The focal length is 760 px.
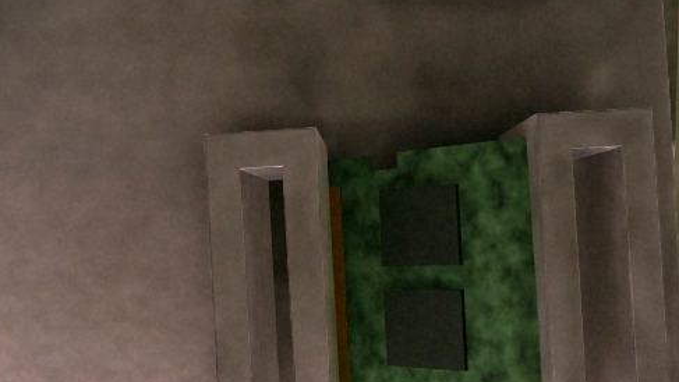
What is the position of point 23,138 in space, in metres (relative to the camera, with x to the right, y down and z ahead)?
(-0.045, -0.007, 0.110)

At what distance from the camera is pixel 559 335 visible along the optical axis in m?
0.08

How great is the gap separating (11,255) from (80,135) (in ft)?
0.06

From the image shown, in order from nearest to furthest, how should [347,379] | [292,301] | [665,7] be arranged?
[292,301], [347,379], [665,7]

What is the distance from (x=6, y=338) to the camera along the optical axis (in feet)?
0.36

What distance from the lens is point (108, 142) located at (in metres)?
0.11

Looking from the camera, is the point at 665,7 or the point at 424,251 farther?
the point at 665,7

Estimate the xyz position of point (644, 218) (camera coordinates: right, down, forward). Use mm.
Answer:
(33, 3, 81)

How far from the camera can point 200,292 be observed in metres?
0.11

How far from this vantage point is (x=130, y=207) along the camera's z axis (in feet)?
0.36

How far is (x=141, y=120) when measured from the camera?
109 mm

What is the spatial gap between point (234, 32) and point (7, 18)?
0.03 meters

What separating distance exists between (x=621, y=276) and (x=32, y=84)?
84 millimetres

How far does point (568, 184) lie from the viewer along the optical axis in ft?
0.27

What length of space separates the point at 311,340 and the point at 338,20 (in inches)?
1.89

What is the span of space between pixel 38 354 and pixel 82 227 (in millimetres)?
19

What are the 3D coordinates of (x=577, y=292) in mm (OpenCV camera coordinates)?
(26, 11, 81)

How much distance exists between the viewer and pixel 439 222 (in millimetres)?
94

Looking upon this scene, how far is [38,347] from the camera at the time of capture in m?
0.11

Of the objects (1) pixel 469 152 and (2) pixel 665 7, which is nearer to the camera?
(1) pixel 469 152

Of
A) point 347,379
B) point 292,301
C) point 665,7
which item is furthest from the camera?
point 665,7

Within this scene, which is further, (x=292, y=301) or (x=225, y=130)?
(x=225, y=130)

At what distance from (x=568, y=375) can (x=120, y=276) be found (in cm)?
6.3
